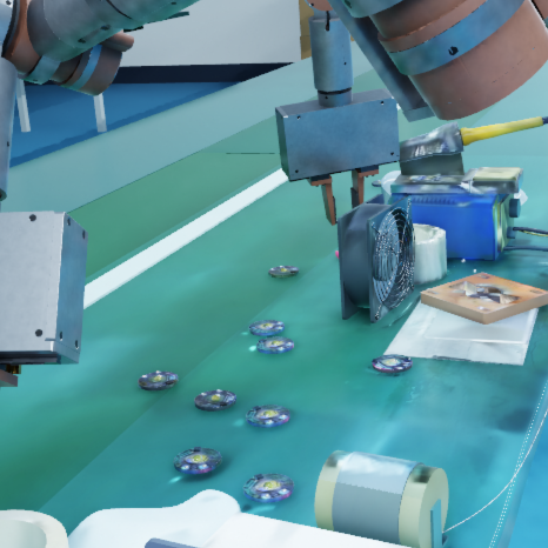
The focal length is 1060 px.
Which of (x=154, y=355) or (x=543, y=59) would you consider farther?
(x=154, y=355)

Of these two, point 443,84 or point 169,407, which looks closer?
point 443,84

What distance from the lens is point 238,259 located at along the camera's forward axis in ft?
4.782

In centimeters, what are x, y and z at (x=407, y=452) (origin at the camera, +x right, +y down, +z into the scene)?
(11.2, 14.9, 88.6)

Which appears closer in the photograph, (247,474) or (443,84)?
(443,84)

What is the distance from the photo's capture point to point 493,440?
895 mm

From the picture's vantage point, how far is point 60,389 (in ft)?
3.494

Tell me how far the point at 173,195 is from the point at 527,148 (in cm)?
69.0

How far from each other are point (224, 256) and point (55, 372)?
416mm

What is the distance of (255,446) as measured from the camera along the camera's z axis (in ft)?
3.003

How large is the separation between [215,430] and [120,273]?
51.6 cm

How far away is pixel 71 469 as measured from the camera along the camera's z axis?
89.9cm

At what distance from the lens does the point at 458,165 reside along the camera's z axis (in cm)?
141.6

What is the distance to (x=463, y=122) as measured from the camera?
7.664 feet

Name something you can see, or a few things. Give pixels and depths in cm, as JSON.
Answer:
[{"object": "black fan", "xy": [379, 226], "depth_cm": 116.5}, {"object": "orange fixture board", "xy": [503, 298], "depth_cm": 119.7}, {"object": "round circuit board", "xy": [278, 483], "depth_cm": 84.0}, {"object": "white rectangular sheet", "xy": [423, 328], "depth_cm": 114.9}]

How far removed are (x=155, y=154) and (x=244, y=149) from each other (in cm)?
18.7

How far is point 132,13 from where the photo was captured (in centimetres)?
58.8

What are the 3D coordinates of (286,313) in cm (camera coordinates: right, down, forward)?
(1.4, 4.6, 123.3)
